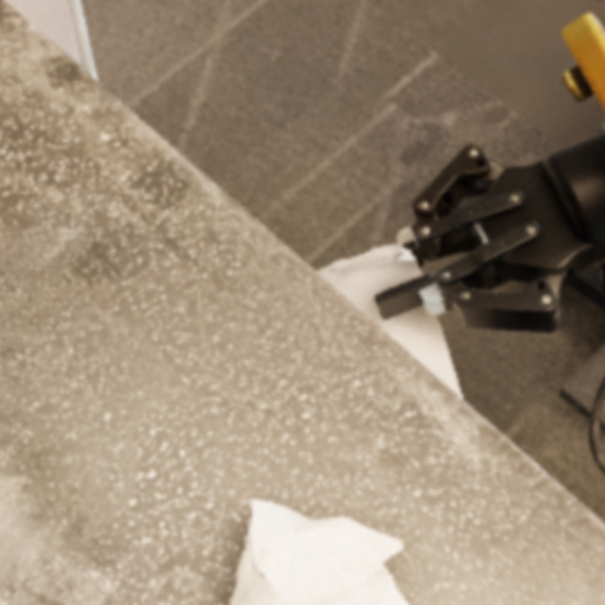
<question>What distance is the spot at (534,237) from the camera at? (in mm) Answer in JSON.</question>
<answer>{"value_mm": 954}</answer>
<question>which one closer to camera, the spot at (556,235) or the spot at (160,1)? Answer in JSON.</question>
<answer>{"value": "spot at (556,235)"}</answer>
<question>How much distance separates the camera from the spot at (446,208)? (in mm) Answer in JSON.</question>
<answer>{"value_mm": 1009}</answer>
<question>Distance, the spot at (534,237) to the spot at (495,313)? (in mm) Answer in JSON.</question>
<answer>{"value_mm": 52}</answer>
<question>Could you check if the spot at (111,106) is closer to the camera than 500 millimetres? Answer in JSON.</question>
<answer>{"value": false}</answer>
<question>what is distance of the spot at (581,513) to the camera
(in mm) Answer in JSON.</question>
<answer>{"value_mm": 804}</answer>
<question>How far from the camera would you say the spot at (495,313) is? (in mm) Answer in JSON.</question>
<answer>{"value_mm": 944}</answer>
